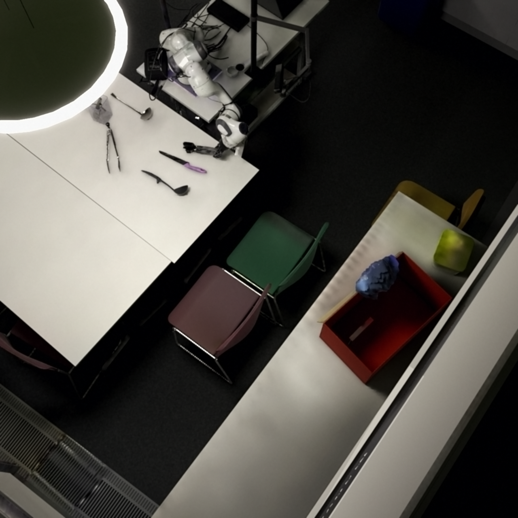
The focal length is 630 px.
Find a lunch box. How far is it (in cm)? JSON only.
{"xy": [450, 260], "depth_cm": 289.8}
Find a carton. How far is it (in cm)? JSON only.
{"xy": [357, 335], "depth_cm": 259.2}
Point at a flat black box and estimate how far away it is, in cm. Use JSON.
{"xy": [238, 21], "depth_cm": 402.3}
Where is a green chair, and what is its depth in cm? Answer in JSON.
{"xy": [274, 254], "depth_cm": 379.9}
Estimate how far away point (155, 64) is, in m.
3.861
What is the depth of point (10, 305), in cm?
338.8
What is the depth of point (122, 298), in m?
3.393
